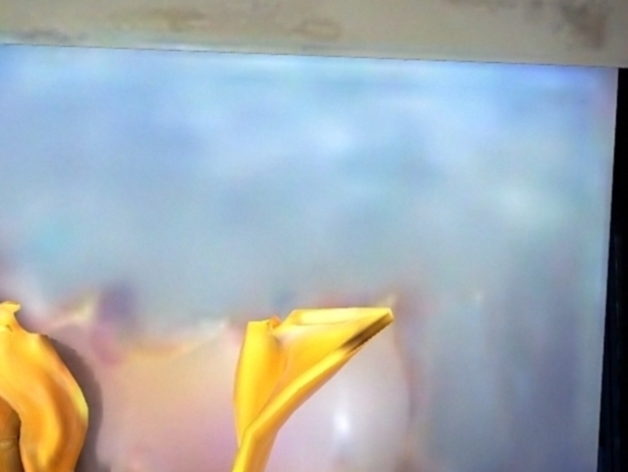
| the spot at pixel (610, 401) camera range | 93.5 cm |
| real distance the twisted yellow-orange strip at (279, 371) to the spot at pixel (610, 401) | 81.4 cm |
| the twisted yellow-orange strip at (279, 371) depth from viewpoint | 18.8 cm |
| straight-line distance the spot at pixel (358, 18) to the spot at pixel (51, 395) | 21.1 cm |
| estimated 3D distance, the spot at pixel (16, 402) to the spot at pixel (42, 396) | 1.1 cm |
